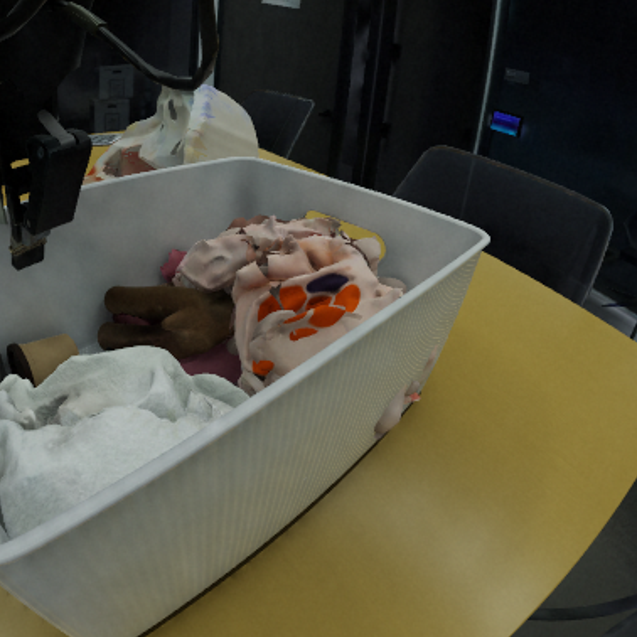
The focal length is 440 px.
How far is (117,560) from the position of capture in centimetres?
12.5

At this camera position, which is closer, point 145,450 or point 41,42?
point 41,42

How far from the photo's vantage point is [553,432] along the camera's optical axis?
376 mm

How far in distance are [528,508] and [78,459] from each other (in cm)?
31.3

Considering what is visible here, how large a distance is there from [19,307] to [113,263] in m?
0.100

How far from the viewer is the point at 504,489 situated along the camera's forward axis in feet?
1.034

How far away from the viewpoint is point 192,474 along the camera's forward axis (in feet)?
0.450

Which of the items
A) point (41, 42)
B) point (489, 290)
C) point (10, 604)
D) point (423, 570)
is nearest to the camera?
point (41, 42)

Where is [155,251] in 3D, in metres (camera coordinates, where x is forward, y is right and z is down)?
(0.417, -0.161, -0.066)

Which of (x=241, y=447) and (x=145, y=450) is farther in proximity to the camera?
(x=145, y=450)

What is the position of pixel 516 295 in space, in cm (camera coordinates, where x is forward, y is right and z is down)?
(61.9, 29.6, -3.3)

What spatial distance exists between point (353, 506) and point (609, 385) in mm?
364

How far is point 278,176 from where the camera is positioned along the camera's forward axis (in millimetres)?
445

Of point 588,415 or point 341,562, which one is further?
point 588,415

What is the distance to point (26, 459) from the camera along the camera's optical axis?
17.5 cm

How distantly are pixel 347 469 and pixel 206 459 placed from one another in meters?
0.193

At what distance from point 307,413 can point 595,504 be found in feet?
0.952

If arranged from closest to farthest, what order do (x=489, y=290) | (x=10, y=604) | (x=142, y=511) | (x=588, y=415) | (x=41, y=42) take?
(x=142, y=511) < (x=41, y=42) < (x=10, y=604) < (x=588, y=415) < (x=489, y=290)

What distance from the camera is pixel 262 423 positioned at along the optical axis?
0.159 m

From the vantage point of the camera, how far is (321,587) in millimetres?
236

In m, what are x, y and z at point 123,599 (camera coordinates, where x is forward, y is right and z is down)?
(0.144, -0.077, 0.117)

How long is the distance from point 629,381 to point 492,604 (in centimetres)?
37.3

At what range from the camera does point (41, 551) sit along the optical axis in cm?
9.3
